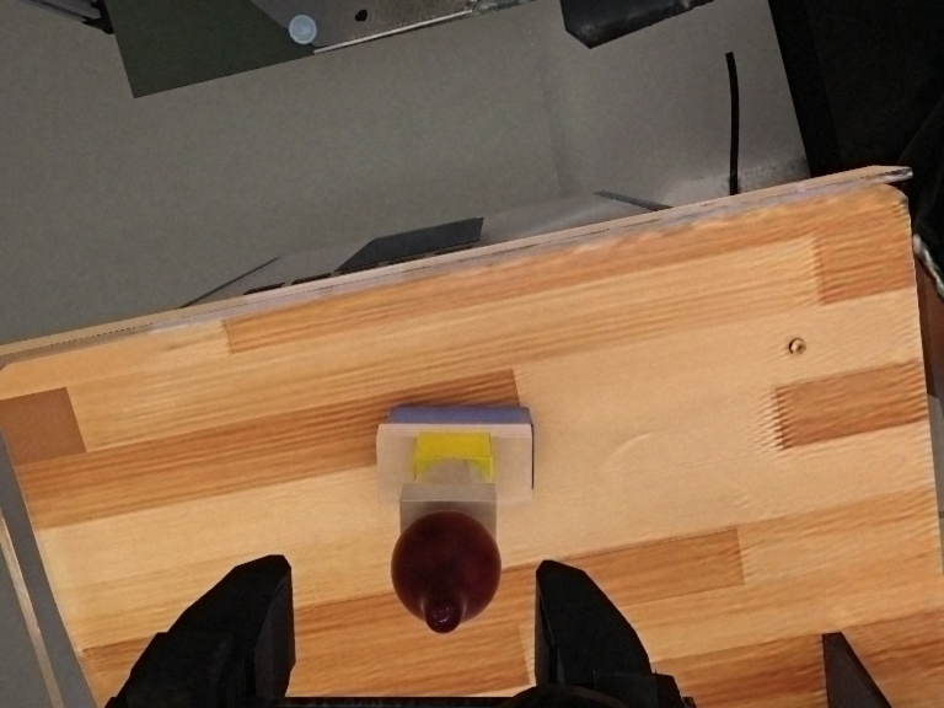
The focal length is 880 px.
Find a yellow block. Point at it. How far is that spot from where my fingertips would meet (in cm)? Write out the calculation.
Where the fingertips would meet: at (414, 609), depth ≈ 18.9 cm
Yellow block: at (432, 449), depth ≈ 31.6 cm
Forward = object depth - fingertip depth = 31.6 - 18.9 = 12.7 cm
Right of the fingertips ≈ -0.2 cm
Down from the fingertips ≈ -2.1 cm
Distance = √(forward² + right² + down²) = √(12.7² + (-0.2)² + (-2.1)²) = 12.9 cm
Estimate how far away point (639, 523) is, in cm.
39.2
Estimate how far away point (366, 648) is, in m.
0.406
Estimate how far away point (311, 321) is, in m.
0.372
